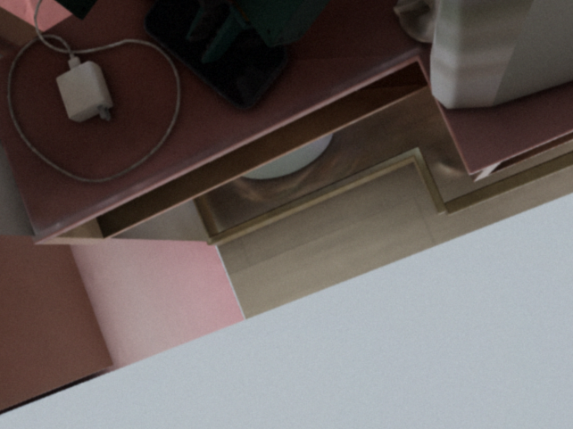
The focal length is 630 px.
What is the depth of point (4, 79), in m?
0.785
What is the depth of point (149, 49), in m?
0.722
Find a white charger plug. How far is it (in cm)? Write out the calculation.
Position in the image: (87, 78)
Endpoints: (76, 66), (92, 116)
Apparent size = √((92 − 76)² + (116 − 66)²) = 52 px
True size ≈ 5.8 cm
Depth = focal length × true size / apparent size = 630 × 5.8 / 52 = 70.3 cm
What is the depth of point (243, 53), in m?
0.673
